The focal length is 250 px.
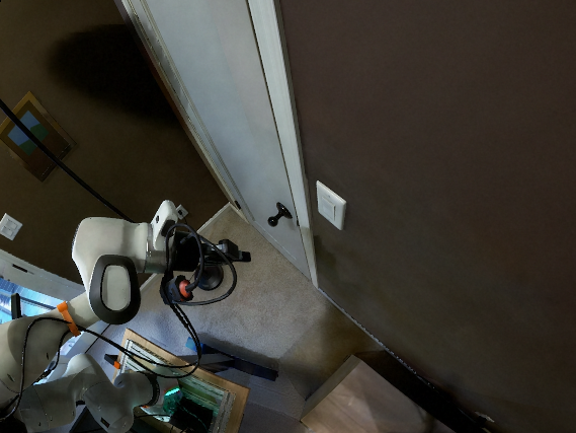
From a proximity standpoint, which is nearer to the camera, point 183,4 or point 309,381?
point 183,4

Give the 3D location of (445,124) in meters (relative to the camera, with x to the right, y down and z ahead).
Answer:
(0.135, -0.080, 0.179)

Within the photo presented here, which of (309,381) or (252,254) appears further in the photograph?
(252,254)

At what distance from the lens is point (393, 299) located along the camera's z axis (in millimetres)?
605

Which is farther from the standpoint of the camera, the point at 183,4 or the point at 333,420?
the point at 333,420

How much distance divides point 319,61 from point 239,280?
156.1cm

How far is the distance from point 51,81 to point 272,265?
1.582 meters

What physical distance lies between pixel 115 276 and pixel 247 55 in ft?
1.266

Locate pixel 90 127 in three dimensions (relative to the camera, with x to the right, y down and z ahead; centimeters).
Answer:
(-83.7, -37.9, 80.4)

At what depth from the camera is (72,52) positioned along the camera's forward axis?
0.552 m

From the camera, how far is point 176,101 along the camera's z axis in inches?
33.84

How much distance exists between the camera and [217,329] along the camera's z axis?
1504mm

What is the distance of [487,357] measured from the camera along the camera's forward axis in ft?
1.223

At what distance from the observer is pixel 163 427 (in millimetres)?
682

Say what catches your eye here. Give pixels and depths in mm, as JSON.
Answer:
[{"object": "floor lamp", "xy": [49, 154], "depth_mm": 512}]

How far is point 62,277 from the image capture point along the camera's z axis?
1.035 m

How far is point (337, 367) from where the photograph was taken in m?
1.303

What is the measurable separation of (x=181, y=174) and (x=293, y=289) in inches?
38.33
